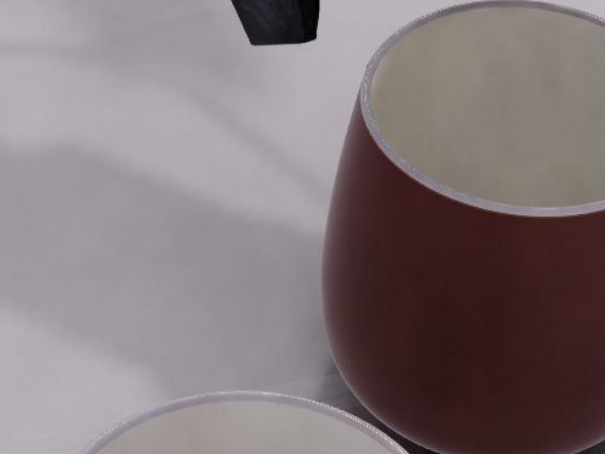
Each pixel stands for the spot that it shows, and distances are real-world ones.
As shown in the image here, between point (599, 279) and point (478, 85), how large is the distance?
0.274ft

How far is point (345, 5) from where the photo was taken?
70.7cm

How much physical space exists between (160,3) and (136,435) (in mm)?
267

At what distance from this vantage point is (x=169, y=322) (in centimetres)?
60.5

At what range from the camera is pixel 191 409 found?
464 mm

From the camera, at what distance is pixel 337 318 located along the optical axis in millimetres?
562

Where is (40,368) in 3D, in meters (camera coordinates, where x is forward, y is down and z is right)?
(0.591, 0.036, -0.067)

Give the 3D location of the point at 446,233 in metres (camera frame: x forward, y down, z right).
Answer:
(0.519, 0.001, 0.033)

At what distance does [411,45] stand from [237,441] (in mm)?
131

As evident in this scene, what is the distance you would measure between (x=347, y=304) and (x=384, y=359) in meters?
0.016

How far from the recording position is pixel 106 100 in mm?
670

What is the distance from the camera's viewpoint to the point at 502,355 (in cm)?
53.3

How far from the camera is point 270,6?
50.7cm

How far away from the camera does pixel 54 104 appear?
668mm

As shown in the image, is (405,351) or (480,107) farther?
(480,107)

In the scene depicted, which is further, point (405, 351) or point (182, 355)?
point (182, 355)
